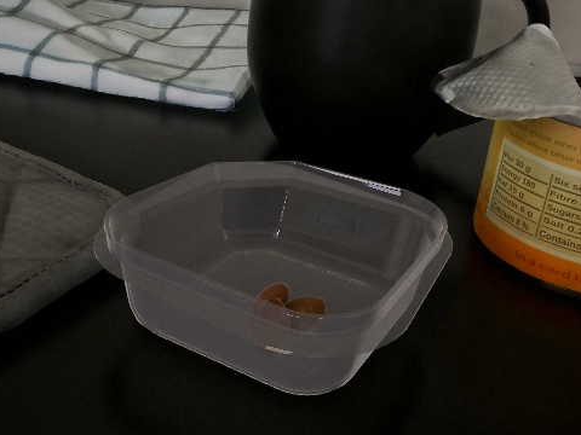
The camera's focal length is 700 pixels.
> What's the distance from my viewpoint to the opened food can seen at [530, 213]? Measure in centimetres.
23.4 centimeters
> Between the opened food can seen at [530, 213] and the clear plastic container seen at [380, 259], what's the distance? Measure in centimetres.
5.4 centimeters
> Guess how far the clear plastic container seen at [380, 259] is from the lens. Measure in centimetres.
23.2 centimeters
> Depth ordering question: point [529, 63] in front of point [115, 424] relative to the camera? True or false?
False
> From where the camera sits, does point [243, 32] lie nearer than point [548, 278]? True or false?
False
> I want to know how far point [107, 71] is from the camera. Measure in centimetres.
37.7 centimeters
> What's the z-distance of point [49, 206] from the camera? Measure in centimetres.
23.8 centimeters
